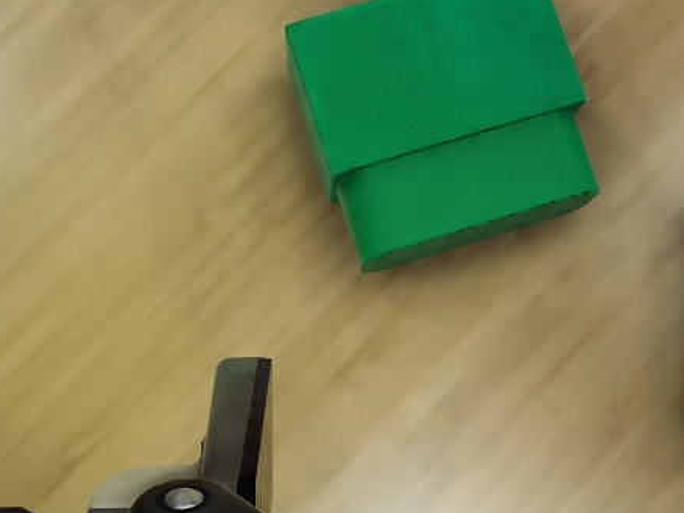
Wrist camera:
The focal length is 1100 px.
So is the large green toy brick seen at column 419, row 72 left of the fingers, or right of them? Hmm, left.
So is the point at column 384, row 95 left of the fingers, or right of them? Hmm, left.
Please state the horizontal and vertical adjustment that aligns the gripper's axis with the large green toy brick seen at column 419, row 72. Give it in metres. The gripper should go 0.013 metres to the left and 0.036 metres up.
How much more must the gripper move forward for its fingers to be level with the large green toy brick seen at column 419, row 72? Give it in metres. Close to 0.100 metres.
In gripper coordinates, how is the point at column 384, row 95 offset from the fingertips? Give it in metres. The TCP reaches the point at column 384, row 95 after a tool-frame translation of 0.021 metres to the left, 0.031 metres up and 0.097 metres forward.
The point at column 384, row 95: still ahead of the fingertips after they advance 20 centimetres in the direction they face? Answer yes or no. No
